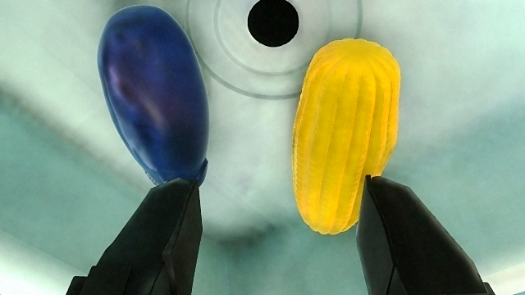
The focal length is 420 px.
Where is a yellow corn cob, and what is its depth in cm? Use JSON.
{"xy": [353, 83], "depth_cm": 12.2}
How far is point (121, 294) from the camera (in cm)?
8.8
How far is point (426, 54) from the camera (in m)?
0.15
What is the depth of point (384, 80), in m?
0.12
